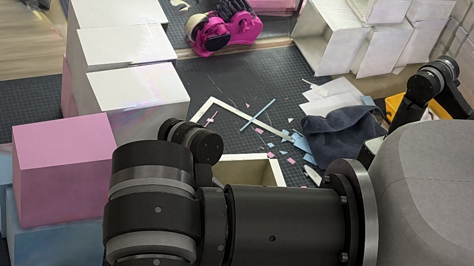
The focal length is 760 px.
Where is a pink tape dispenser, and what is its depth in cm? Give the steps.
Location: (222, 24)
Edges: (193, 46), (254, 11)
Span in the image = sqrt((254 - 193)^2 + (46 - 11)^2) = 70 px
True span: about 17.7 cm
Distance from the camera = focal length * true span / span in the image = 760 * 17.7 / 70 = 192.2 cm
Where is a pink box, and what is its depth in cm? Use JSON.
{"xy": [81, 148], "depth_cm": 122.5}
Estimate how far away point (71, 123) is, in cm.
125.7
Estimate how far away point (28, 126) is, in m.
1.23
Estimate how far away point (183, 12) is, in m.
1.95
